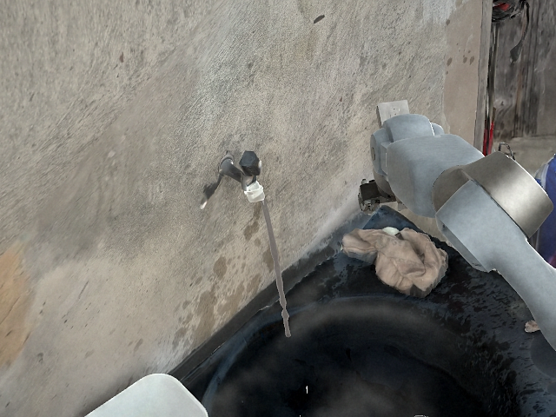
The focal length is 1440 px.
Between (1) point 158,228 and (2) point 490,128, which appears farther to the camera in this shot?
(2) point 490,128

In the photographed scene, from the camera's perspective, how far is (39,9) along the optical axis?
1.52m

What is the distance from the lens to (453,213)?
154.9cm

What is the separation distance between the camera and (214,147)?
188.9 cm

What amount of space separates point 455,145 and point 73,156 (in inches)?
18.29

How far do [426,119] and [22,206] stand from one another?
0.57m

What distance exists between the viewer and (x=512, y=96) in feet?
10.76

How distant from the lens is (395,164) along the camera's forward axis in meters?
1.78

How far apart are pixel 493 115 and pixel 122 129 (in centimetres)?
156.5

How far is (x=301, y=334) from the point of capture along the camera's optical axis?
2201 millimetres

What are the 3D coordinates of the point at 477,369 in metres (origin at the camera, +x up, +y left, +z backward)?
(-0.240, -0.297, -2.141)

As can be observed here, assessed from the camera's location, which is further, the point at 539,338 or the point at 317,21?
the point at 539,338

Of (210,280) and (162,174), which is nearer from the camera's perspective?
(162,174)

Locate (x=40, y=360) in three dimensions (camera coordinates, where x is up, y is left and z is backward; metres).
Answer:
(-0.190, 0.296, -1.791)

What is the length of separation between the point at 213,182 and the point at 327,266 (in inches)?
14.96

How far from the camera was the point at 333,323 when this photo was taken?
2207 millimetres

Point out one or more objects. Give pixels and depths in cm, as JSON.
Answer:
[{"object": "beige crumpled rag", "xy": [412, 264], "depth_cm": 220.5}, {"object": "dark grey tap handle", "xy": [254, 167], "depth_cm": 186.6}, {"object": "dark grey wall tap", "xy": [224, 171], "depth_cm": 192.2}]

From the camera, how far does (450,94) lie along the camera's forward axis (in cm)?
234.3
